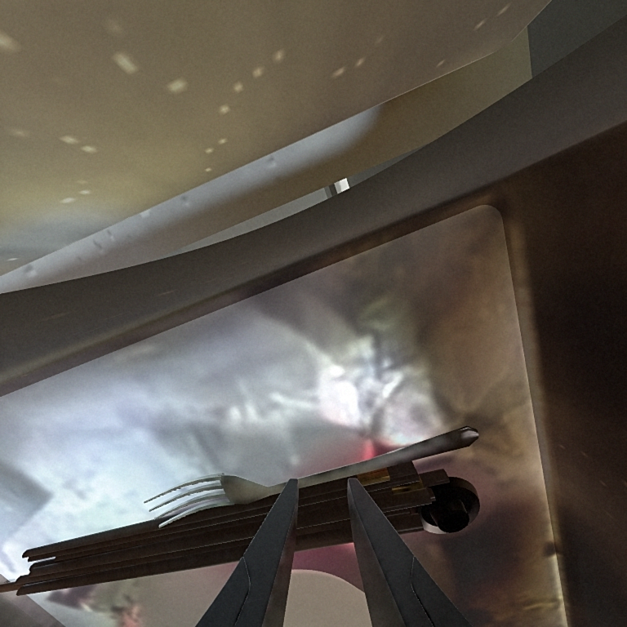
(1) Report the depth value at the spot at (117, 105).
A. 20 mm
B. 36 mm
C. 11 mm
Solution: B. 36 mm
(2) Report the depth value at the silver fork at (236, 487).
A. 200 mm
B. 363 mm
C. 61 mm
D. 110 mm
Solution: D. 110 mm
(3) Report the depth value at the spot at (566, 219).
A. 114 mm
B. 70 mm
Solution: B. 70 mm
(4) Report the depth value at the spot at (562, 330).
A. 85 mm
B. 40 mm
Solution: A. 85 mm
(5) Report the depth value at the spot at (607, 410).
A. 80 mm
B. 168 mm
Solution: A. 80 mm
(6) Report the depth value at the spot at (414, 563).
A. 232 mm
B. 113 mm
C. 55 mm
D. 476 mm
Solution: C. 55 mm
